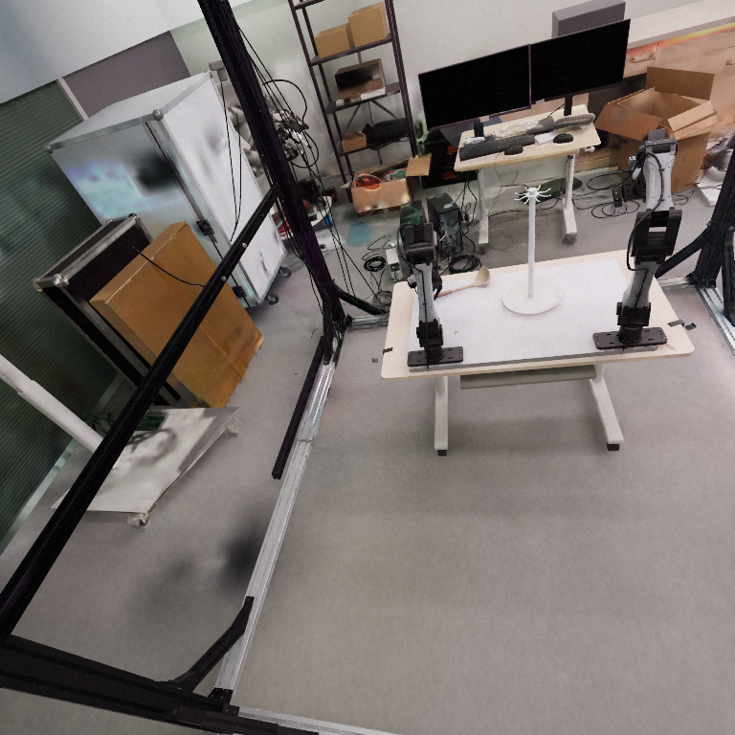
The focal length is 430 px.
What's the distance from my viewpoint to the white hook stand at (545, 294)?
1.62 m
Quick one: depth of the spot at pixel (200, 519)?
2.12 m
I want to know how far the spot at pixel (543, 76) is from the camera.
2.51 m
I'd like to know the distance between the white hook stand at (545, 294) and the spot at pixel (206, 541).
1.84 m
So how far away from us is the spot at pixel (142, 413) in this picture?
1.23 m
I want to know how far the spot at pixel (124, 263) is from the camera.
2.44 m
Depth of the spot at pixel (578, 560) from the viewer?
1.56 m
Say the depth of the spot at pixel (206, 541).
2.02 m
